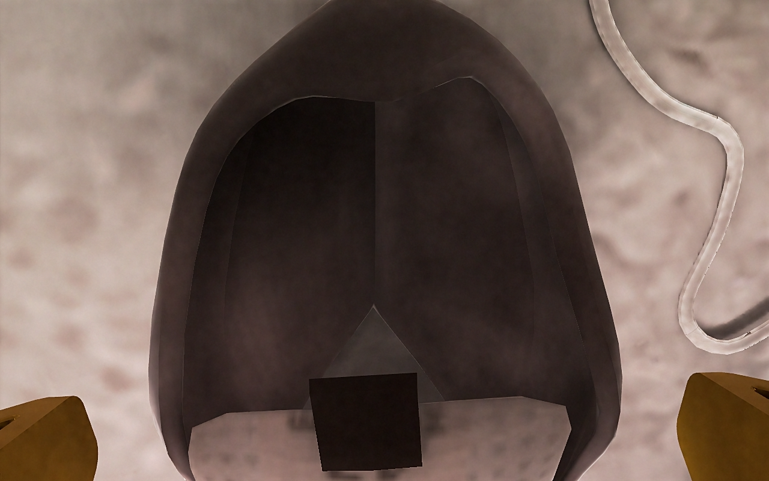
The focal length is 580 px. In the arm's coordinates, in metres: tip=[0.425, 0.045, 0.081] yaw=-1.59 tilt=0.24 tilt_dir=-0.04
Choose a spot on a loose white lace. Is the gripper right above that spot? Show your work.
Loose white lace: at (716, 347)
Going straight down, the gripper lands at: (379, 257)
Error right in the image ≈ 0.110 m
Error up in the image ≈ -0.038 m
Image right, in the arm's axes = (cos(yaw), sin(yaw)) = (cos(-1.59), sin(-1.59)) = (-0.019, -1.000)
Image up, in the arm's axes = (-sin(yaw), cos(yaw)) = (1.000, -0.019)
Move = error right · image right + error up · image up = 0.110 · (-0.019, -1.000) + (-0.038) · (1.000, -0.019) = (-0.040, -0.109) m
Target = tip + move = (0.425, 0.045) + (-0.040, -0.109) = (0.385, -0.064) m
Length of the move = √((-0.040)² + (-0.109)²) = 0.116 m
Lined up (within 0.02 m)? 0.116 ≥ 0.02, so no
